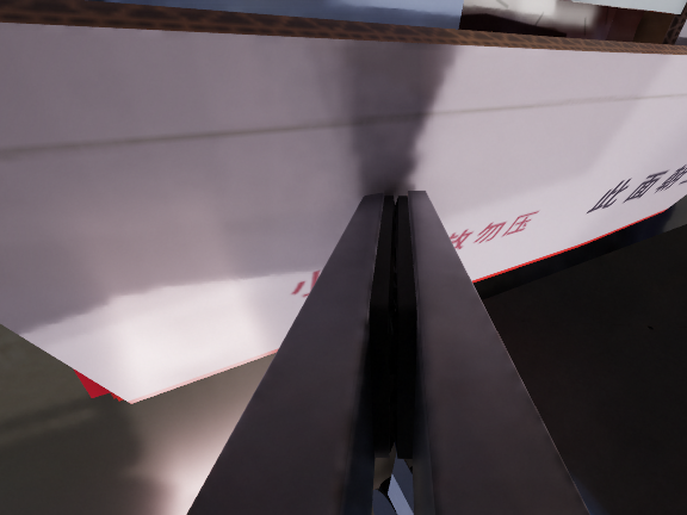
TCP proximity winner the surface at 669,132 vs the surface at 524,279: The surface at 669,132
